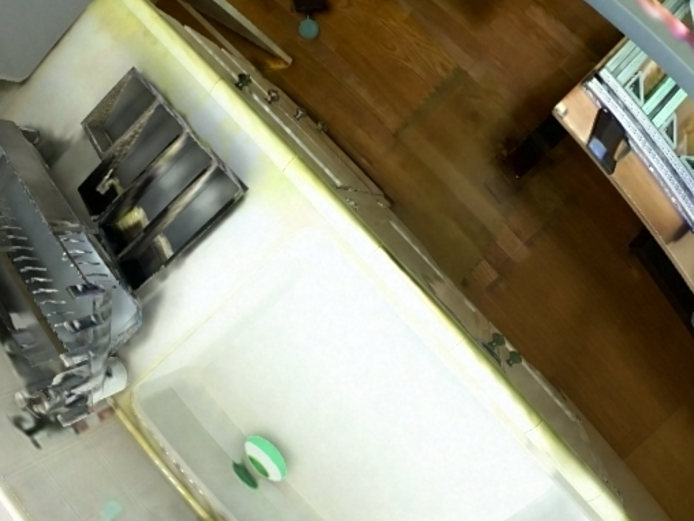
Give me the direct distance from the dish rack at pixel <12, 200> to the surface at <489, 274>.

1.23m

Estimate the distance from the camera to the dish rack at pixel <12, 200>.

0.71m

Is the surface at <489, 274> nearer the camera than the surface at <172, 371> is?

Nope

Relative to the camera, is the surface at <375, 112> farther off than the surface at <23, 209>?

Yep

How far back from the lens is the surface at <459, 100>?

1.41m

